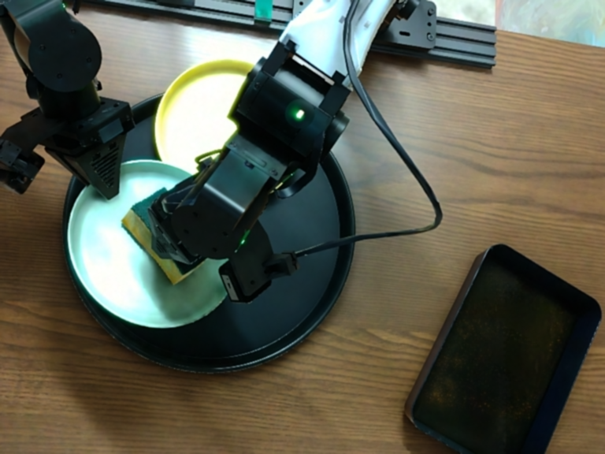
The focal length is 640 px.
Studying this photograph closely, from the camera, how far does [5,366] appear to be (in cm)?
75.0

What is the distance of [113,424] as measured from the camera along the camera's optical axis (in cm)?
76.4

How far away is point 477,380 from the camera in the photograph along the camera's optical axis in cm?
85.4

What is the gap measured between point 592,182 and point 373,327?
398 mm

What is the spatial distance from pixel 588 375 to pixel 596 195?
25.9 cm

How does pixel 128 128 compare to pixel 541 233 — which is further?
pixel 541 233

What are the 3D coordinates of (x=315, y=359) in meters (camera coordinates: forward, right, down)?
(0.823, 0.017, 0.170)

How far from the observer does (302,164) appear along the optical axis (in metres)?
0.519

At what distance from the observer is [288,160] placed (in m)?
0.513

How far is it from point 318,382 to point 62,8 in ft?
1.747

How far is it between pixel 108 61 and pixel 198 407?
0.456 meters

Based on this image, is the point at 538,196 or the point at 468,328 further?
the point at 538,196

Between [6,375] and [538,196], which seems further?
[538,196]

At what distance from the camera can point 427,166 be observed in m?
0.894

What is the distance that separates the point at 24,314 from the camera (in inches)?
30.04

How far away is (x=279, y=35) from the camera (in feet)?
2.891

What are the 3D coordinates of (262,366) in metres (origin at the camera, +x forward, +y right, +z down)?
(0.808, -0.050, 0.176)
